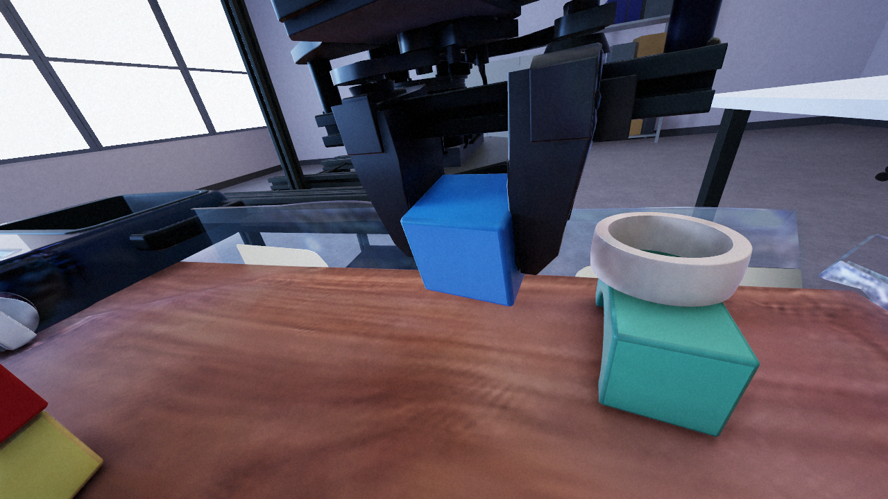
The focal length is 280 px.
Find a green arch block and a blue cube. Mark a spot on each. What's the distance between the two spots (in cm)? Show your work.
Green arch block: pixel (651, 369), depth ≈ 7.8 cm
Blue cube: pixel (457, 240), depth ≈ 7.4 cm
Offset across the image ≈ 6.4 cm
Depth offset = 7.8 - 7.4 = 0.4 cm
Total distance = sqrt(offset across the image^2 + depth offset^2) = sqrt(6.4^2 + 0.4^2) = 6.4 cm
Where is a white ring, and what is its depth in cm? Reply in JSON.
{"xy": [708, 281], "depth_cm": 7.8}
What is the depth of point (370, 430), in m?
0.094
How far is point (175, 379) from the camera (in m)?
0.123
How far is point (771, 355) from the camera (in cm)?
10.1
